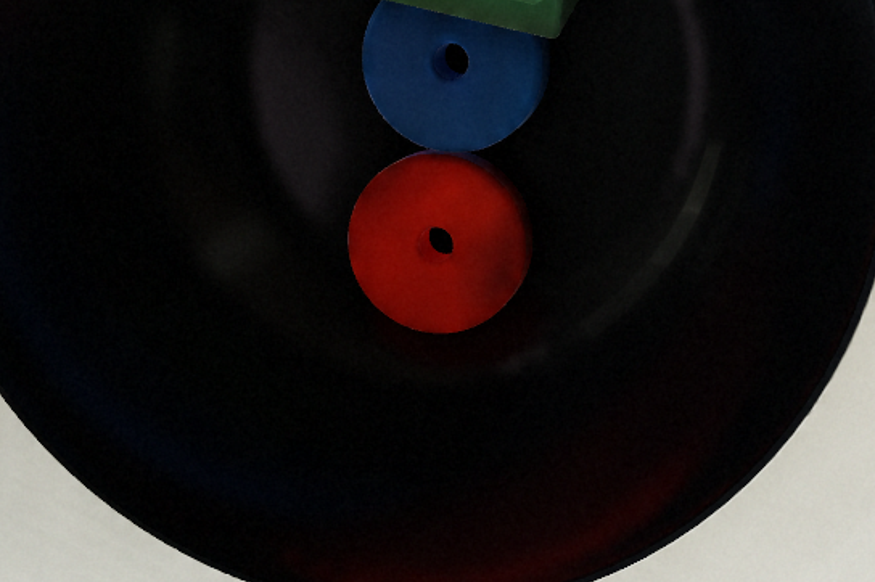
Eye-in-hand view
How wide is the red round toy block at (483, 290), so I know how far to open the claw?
About 0.037 m
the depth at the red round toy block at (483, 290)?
About 0.342 m
